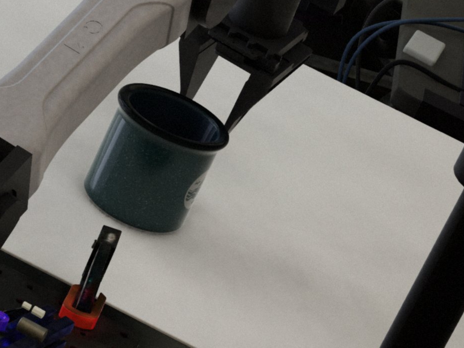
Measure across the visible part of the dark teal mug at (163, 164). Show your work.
Real size ≈ 9.5 cm
Endpoints: (104, 134), (202, 184)
Size in the image = √((202 - 104)² + (184 - 134)²) = 110 px
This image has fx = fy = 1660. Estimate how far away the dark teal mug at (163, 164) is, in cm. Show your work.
Depth = focal length × real size / size in the image = 1660 × 9.5 / 110 = 143.4 cm
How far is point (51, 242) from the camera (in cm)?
134.7
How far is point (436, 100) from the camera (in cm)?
235.4
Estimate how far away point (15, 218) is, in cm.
107.2
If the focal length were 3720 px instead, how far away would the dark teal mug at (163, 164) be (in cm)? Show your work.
Depth = focal length × real size / size in the image = 3720 × 9.5 / 110 = 321.3 cm
